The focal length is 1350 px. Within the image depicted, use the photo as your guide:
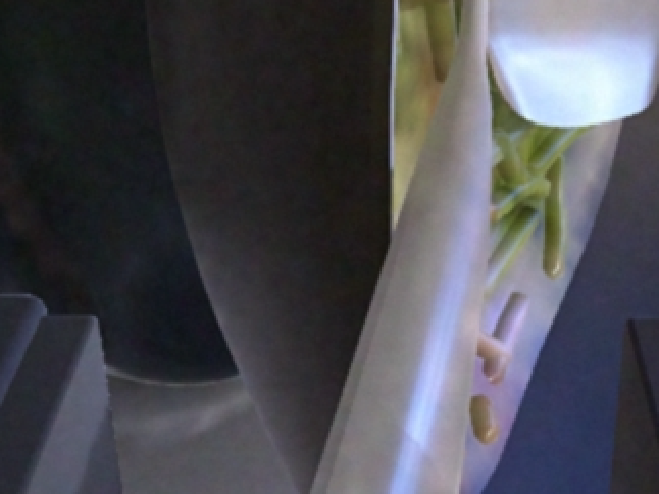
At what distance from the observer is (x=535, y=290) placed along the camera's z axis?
1.300 ft

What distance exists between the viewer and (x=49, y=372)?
0.238 ft

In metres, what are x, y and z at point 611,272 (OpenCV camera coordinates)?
(0.087, 0.008, 0.415)

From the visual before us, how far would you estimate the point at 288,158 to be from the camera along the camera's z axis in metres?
0.16

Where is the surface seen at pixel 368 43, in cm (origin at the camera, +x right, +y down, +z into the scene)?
(0.4, -2.1, 14.1)

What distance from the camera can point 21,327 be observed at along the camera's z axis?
0.08 m

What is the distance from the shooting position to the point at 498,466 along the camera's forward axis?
1.157ft

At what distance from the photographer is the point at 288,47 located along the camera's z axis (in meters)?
0.16

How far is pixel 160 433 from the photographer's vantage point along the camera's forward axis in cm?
34.9

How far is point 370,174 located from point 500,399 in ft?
0.76

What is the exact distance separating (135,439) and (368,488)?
0.876ft

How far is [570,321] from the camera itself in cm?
40.1

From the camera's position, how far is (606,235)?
41.9cm

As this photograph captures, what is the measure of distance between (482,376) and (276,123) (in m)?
0.21

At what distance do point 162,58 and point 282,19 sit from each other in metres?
0.06

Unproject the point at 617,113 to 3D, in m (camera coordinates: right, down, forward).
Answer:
(0.080, -0.037, 0.373)
